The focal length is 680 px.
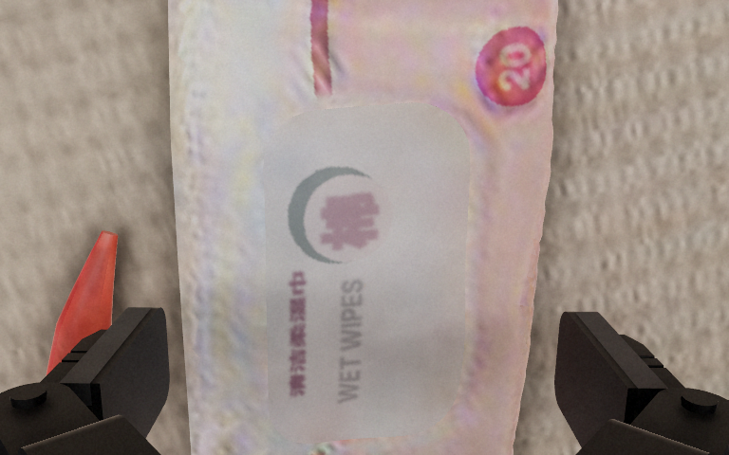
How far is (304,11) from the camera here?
14.7 cm

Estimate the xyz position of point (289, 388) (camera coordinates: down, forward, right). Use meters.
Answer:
(0.041, 0.173, -0.019)

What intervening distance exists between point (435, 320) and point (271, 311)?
0.131 feet

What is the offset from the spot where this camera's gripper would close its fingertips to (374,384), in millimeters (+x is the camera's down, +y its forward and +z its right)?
(15, 19, 3)

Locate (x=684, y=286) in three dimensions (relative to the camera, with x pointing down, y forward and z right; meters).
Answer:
(0.017, 0.191, 0.090)

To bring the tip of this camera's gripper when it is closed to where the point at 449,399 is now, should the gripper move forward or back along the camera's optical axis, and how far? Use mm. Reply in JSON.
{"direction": "forward", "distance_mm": 19}

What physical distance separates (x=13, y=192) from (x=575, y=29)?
0.153 m

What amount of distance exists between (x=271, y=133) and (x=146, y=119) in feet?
0.139

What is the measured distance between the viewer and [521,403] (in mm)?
198

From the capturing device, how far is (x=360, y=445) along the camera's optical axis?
18.4 centimetres

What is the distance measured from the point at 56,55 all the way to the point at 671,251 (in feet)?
0.563

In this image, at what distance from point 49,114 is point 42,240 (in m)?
0.034

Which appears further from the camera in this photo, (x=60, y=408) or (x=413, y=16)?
(x=413, y=16)

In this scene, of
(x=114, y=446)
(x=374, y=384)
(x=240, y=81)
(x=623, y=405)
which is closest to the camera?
(x=114, y=446)

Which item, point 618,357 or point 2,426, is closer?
point 2,426

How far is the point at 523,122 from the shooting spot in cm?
15.4

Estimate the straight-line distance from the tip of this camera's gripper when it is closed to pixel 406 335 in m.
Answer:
0.016

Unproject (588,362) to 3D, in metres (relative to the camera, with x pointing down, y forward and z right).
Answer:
(0.026, 0.129, 0.043)

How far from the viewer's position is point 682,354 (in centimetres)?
19.6

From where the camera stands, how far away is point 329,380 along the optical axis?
0.173m

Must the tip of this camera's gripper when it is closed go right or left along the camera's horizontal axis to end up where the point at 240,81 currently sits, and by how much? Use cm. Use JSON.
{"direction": "left", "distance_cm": 2.7}

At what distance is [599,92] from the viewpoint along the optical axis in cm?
17.6

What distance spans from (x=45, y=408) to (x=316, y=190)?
75mm

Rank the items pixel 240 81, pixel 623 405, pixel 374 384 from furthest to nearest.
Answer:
pixel 374 384, pixel 240 81, pixel 623 405

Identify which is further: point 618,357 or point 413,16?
point 413,16

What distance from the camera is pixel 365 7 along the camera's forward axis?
0.488 ft

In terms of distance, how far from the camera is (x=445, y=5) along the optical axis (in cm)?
14.9
